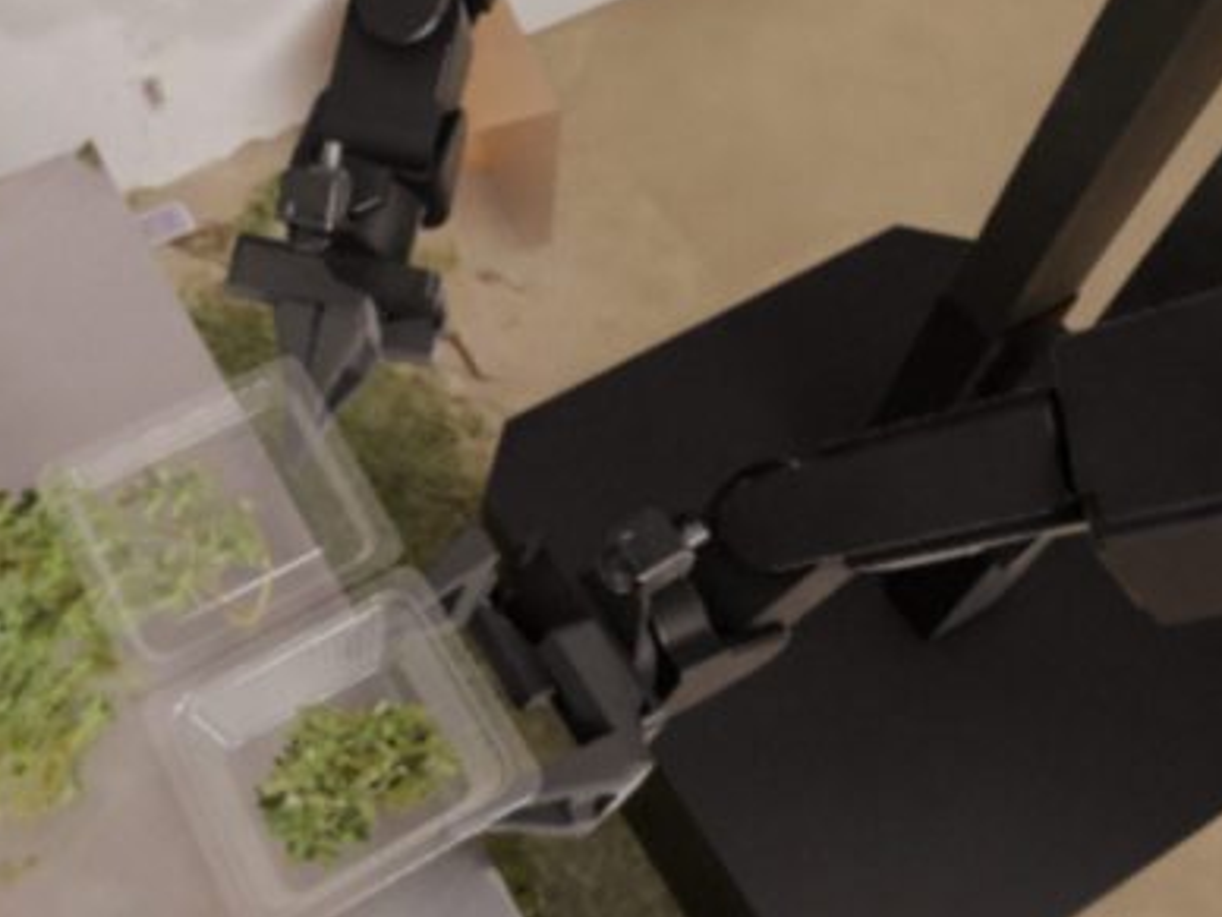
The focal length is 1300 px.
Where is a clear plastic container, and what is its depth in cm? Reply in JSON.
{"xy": [187, 549], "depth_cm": 58.1}
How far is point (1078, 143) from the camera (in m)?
0.741
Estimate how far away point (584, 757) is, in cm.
53.9
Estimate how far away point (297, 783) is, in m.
0.551
